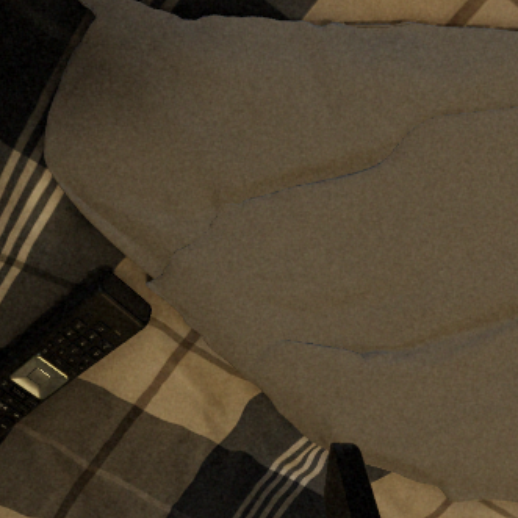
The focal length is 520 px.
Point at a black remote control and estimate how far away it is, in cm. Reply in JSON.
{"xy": [46, 357], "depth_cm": 38.0}
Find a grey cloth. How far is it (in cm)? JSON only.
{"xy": [453, 337], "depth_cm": 38.7}
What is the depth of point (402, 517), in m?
0.49
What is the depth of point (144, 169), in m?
0.33
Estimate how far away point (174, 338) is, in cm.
40.1
